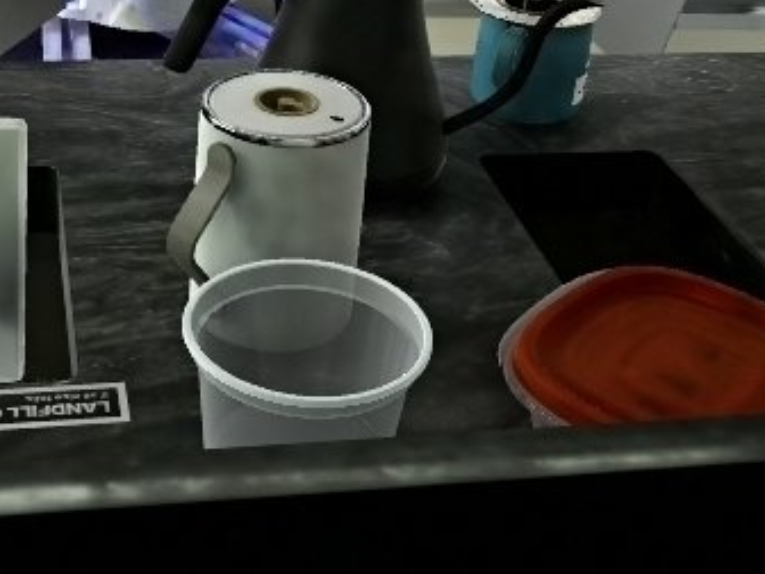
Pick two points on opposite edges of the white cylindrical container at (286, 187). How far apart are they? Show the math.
Physical size ~ 9.2 cm
Edges: (196, 179), (363, 195)
Size in the image = sqrt((363 - 196)**2 + (195 - 179)**2) = 168 px
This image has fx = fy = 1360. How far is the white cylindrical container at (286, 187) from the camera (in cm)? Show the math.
Depth = focal length * physical size / size in the image = 1360 * 9.2 / 168 = 74.5 cm
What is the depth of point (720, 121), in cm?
105.7
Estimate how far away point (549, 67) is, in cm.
99.7
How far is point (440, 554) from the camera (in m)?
0.53
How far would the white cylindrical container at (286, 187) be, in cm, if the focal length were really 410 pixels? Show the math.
Depth = focal length * physical size / size in the image = 410 * 9.2 / 168 = 22.5 cm
